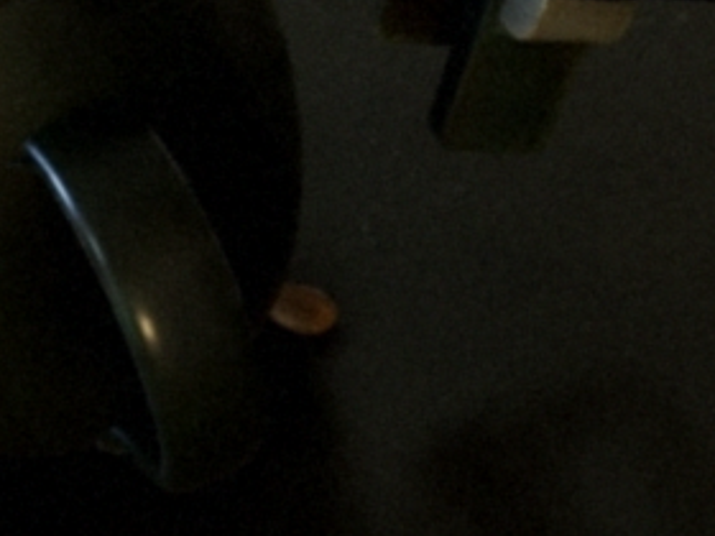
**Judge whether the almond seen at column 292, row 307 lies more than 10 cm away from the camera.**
yes

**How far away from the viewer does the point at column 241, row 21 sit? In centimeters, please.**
22.1 cm

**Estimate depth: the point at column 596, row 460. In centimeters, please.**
25.9 cm

